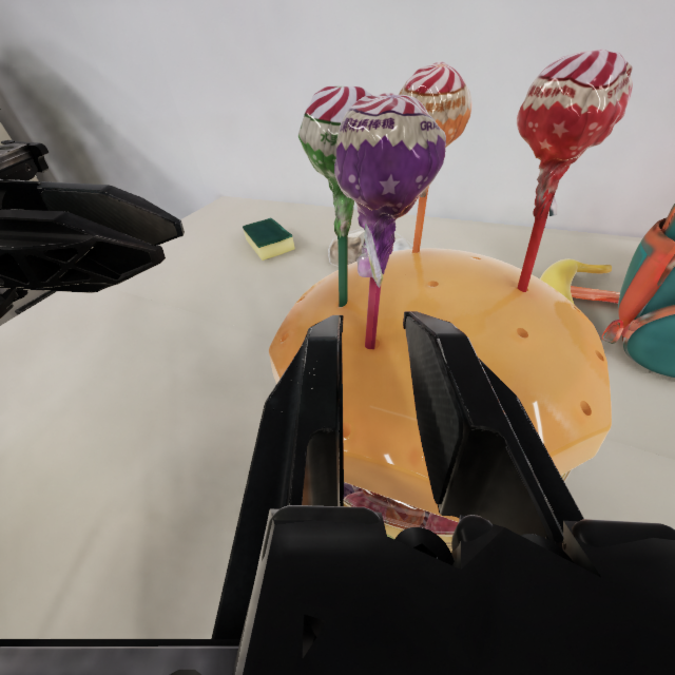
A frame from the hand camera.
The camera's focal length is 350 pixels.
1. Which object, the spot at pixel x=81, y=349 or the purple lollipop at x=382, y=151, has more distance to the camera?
The spot at pixel x=81, y=349.
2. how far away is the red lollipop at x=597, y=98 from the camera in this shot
93 mm.
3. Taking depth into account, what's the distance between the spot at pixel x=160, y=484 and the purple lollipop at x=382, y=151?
367 mm.
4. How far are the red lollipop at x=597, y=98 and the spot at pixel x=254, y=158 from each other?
816 mm.
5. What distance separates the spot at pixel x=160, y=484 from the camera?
338 mm.
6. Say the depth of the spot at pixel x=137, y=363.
469 mm.
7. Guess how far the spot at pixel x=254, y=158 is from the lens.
788 mm.
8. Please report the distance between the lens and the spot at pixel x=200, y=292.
580 mm.
